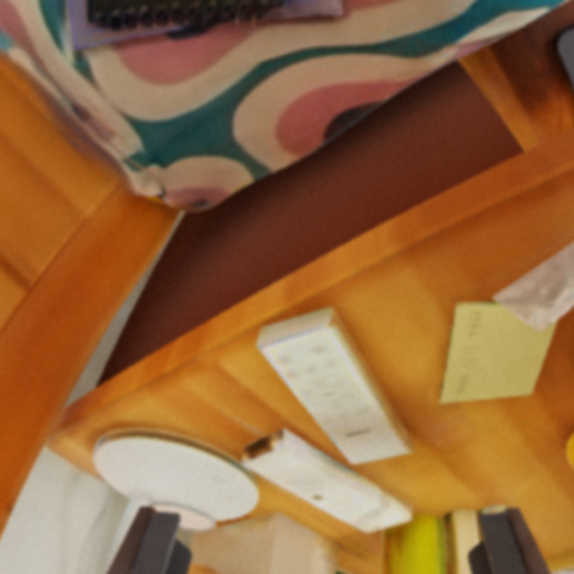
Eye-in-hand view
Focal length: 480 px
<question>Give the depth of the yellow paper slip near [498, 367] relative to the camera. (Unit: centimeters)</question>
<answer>Seen from the camera, the yellow paper slip near [498, 367] lies at a depth of 26.4 centimeters.</answer>
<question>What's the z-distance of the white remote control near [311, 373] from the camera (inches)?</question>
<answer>In camera coordinates, the white remote control near [311, 373] has a depth of 10.2 inches.</answer>
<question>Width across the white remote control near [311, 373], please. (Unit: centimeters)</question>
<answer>The real-world width of the white remote control near [311, 373] is close to 4.6 centimeters.</answer>
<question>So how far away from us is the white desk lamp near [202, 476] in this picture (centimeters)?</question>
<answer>Along the camera's viewing axis, the white desk lamp near [202, 476] is 35.7 centimeters out.</answer>
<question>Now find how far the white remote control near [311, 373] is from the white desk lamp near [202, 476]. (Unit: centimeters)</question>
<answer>The real-world distance between the white desk lamp near [202, 476] and the white remote control near [311, 373] is approximately 16.3 centimeters.</answer>
